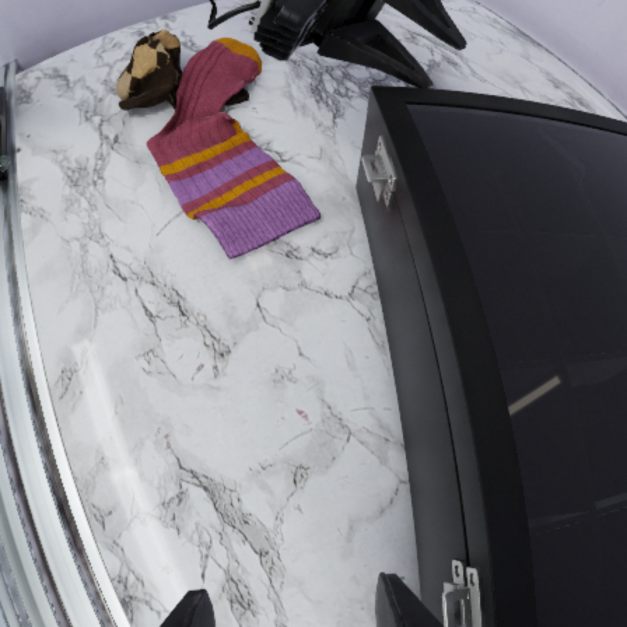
Q1. How far into the scene is the point at (66, 560), counting from the camera, in meters? Roughly is fine.
A1. 0.20

Q2. How far is the point at (28, 391) from where the picture was taken, in meters? Roughly is fine.
A2. 0.26

Q3. between the point at (365, 300) and the point at (128, 170) which is further from camera
A3. point at (128, 170)

Q4. Find the depth of the point at (365, 263). Report lengths in meters. Roughly is fine.
A4. 0.30

Q5. Depth to the point at (316, 472), please. Report lengths in meters. Roughly is fine.
A5. 0.24

Q6. need distance the point at (365, 263) to the point at (316, 472)
Report lengths in meters. Roughly is fine.
A6. 0.15

Q7. Tell me if the point at (74, 247) is beyond 0.7 m from the camera.
A7. no

